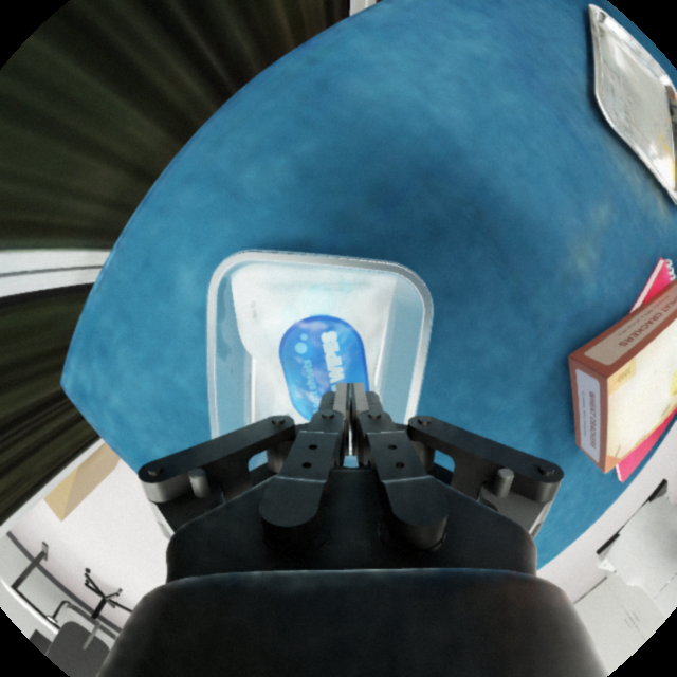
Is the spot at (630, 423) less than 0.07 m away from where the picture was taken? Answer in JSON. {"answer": false}
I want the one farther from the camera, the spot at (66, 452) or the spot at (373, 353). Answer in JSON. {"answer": "spot at (66, 452)"}
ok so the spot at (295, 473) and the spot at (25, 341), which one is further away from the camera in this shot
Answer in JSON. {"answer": "spot at (25, 341)"}
